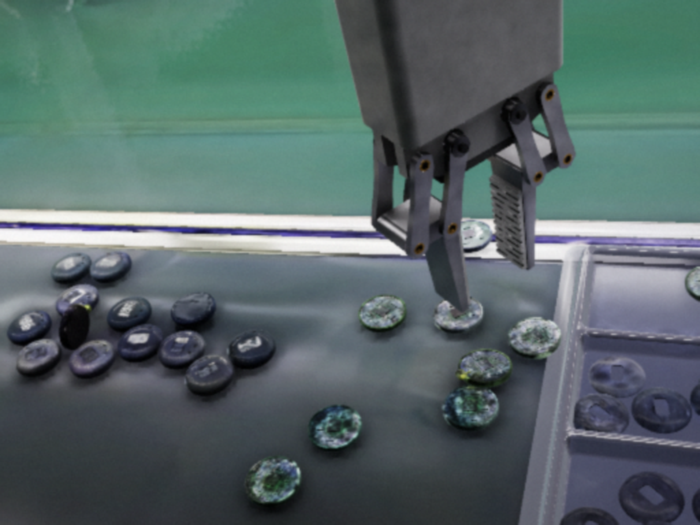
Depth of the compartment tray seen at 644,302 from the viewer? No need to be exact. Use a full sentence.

The depth at the compartment tray seen at 644,302 is 49 centimetres.

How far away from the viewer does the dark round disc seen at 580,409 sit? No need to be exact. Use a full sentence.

Measured from the camera, the dark round disc seen at 580,409 is 44 centimetres away.

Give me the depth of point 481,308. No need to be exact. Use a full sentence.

Looking through the camera, point 481,308 is about 50 centimetres away.

